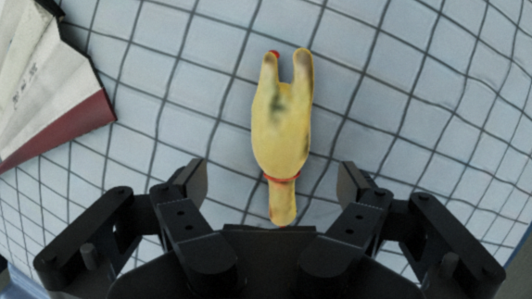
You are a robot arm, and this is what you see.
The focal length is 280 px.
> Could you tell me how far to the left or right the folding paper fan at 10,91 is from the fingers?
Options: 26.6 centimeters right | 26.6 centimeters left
26.6 centimeters left
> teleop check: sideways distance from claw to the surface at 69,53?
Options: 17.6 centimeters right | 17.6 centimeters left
17.6 centimeters left
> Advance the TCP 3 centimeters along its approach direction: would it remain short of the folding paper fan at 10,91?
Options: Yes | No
Yes
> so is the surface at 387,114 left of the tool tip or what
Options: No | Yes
No
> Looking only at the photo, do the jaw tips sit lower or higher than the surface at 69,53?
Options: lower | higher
lower
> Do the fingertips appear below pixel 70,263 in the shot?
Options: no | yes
no
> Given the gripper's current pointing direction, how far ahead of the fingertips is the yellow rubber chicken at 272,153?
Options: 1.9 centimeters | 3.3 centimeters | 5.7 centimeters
3.3 centimeters
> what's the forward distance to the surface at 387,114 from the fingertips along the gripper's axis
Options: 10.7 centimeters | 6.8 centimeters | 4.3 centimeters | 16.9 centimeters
6.8 centimeters
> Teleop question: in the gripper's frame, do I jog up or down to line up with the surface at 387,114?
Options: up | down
up
